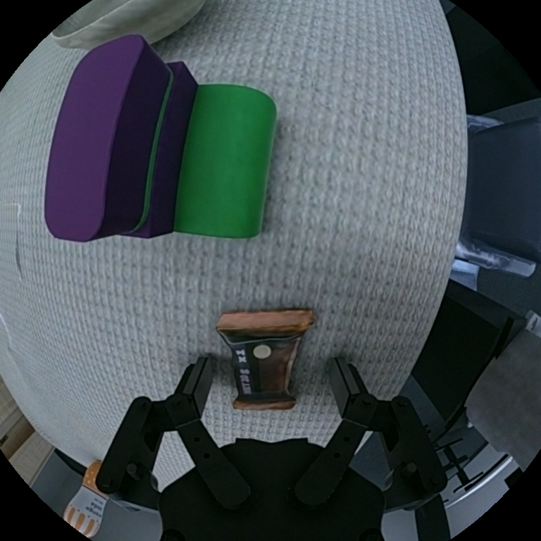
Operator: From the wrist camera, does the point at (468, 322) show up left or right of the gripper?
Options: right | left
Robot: right
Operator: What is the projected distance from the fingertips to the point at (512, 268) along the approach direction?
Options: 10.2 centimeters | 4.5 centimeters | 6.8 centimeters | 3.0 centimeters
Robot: 10.2 centimeters
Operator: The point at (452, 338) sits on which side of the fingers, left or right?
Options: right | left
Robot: right
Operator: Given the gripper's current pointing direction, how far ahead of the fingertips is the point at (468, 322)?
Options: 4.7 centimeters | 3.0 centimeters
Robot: 4.7 centimeters
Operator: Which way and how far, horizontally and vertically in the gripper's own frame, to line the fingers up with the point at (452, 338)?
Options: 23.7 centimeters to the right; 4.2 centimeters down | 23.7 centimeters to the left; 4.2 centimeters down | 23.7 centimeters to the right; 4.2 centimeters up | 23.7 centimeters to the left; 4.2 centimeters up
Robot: 23.7 centimeters to the right; 4.2 centimeters down
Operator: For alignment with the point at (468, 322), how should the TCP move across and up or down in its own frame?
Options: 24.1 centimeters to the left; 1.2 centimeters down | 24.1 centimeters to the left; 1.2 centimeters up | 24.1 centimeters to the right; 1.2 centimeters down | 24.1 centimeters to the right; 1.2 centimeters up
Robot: 24.1 centimeters to the right; 1.2 centimeters down
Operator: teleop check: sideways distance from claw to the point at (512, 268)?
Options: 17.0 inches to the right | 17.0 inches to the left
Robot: 17.0 inches to the right
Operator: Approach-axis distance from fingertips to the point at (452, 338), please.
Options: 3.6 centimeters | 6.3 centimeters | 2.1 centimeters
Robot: 6.3 centimeters
